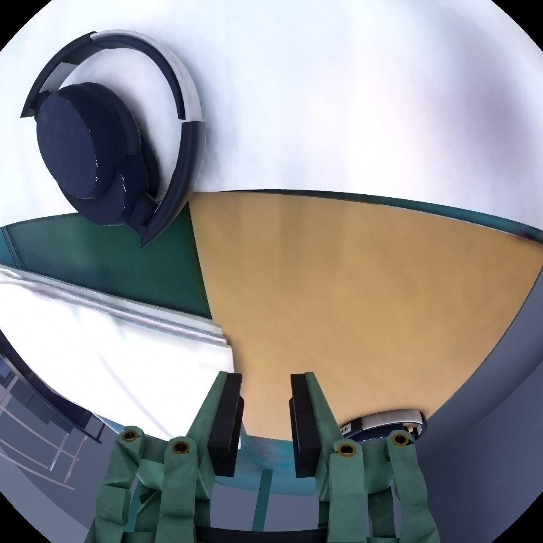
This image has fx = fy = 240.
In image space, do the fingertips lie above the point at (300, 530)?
Yes.

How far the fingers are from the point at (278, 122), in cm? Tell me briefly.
Distance from the fingertips to the point at (278, 122): 15.5 centimeters.

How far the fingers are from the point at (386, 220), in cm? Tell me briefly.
Distance from the fingertips to the point at (386, 220): 13.4 centimeters.

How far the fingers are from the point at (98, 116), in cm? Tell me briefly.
Distance from the fingertips to the point at (98, 116): 18.2 centimeters.

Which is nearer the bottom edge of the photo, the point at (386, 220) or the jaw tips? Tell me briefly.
The jaw tips are nearer the bottom of the photo than the point at (386, 220).

